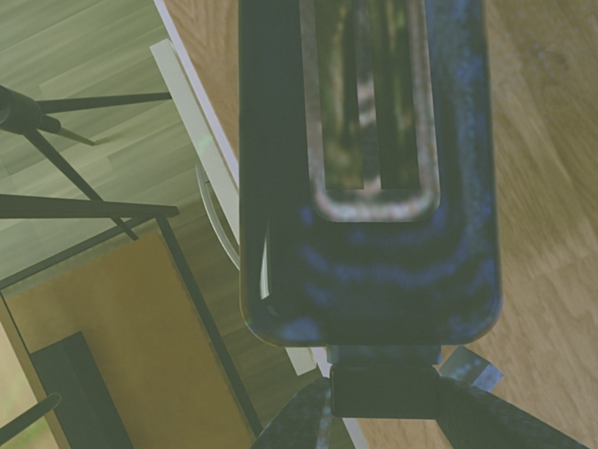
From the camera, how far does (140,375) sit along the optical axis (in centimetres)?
111.7

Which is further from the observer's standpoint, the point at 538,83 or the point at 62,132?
the point at 62,132

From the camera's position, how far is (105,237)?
1.131 m

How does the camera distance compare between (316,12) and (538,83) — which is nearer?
(316,12)

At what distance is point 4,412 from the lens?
1.514 ft

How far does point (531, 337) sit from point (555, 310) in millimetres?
25

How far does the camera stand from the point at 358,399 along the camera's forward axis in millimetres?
135

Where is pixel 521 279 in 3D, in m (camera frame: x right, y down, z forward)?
(0.156, 0.039, 0.317)

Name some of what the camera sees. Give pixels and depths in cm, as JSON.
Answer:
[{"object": "black toaster", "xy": [351, 251], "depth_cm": 14.9}]

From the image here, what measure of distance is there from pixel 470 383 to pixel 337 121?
9.5 cm

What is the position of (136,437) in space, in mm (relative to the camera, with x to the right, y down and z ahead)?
(-401, 527, 1121)

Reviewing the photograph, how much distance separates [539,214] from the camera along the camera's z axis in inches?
12.44

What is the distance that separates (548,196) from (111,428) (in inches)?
43.08

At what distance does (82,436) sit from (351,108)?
1.148m

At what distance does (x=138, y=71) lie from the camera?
126.4 cm

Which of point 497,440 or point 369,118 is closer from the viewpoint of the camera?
point 497,440

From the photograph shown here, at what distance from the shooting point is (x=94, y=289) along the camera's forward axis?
1119 millimetres

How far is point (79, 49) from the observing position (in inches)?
50.01
